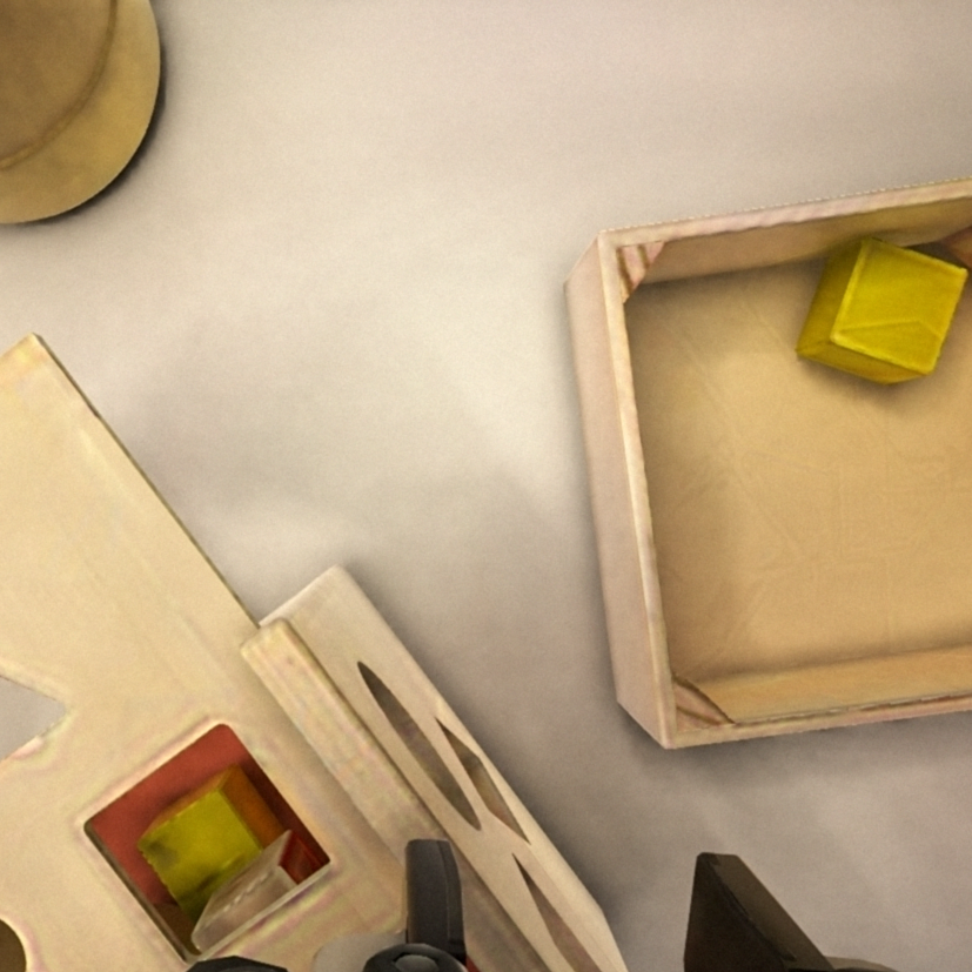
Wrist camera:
Measured across, the yellow block located at (890, 297) comes to 1.5in.
The camera sees the yellow block located at (890, 297) at a depth of 11.1in.
